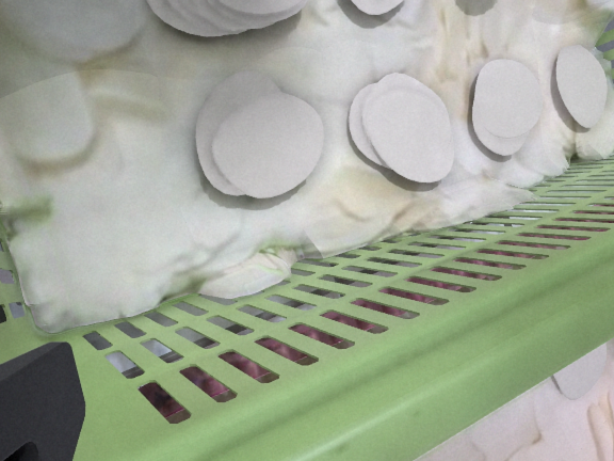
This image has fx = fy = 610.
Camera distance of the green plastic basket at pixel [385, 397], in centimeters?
17 centimeters
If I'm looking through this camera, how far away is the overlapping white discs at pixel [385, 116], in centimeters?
35 centimeters
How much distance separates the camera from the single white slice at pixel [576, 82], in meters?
0.45 meters
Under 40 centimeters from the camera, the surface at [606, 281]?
yes
